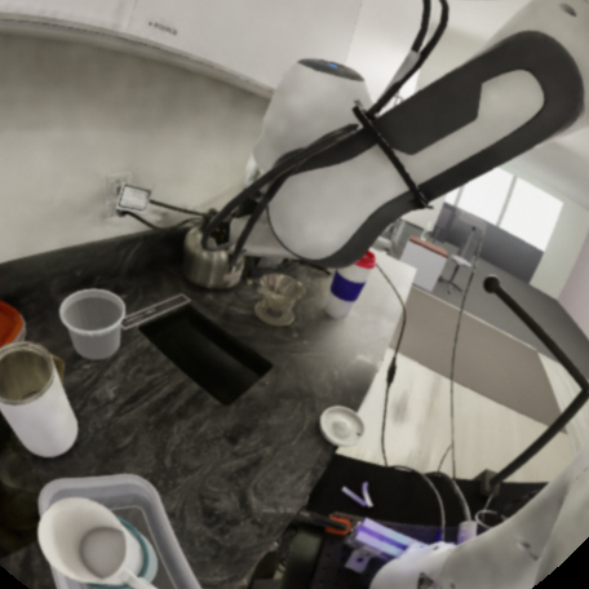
The photo places the white round lid at 341,425 at a depth of 45 centimetres.
The direct distance between the white round lid at 341,425 and the white cup at 109,527 works out to 37 centimetres.
Measured from the camera, the point at 346,204 is 17 centimetres away.
Comparing the round clear plastic tub at 97,328 and the metal filter cone at 273,287, the more distant object is the metal filter cone.
